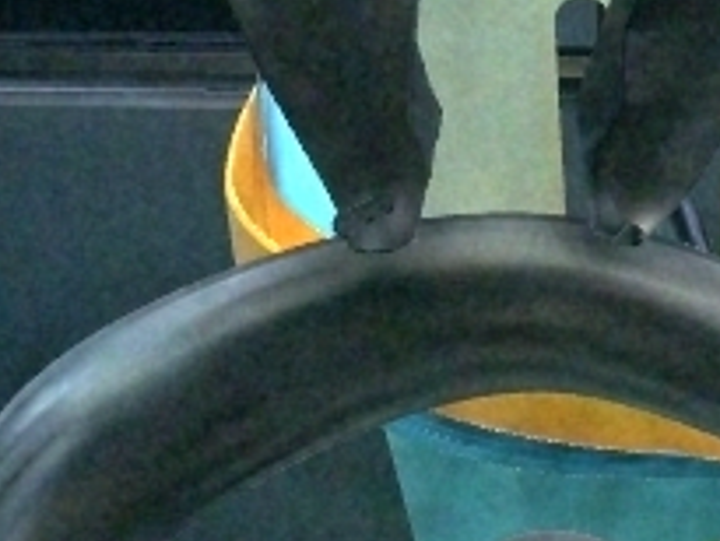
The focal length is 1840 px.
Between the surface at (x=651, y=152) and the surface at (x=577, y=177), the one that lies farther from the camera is the surface at (x=577, y=177).
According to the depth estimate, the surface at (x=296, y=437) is 14 centimeters from the camera.
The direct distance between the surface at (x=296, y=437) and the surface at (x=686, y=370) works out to 3 centimeters.
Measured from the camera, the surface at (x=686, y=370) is 14 centimeters away.
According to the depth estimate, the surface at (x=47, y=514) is 14 centimeters from the camera.
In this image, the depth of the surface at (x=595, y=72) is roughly 13 centimeters.
